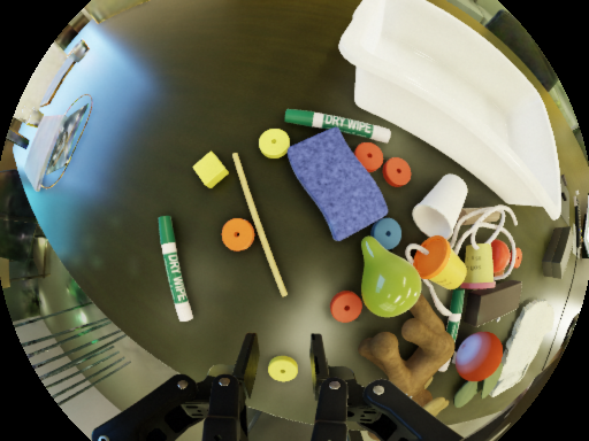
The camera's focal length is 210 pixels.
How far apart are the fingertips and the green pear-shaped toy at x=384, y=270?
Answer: The gap is 107 mm.
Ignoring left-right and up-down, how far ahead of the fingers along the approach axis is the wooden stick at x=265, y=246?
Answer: Around 103 mm to go.
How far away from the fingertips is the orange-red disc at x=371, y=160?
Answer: I estimate 196 mm.
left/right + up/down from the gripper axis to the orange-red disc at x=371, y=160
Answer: It's 90 mm right and 128 mm up in the gripper's frame.
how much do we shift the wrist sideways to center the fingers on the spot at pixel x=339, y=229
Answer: Best guess: 50 mm right.
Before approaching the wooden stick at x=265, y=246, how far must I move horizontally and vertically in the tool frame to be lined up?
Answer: To line the gripper up with the wooden stick at x=265, y=246 in its own frame, it should move 24 mm left and 36 mm up.
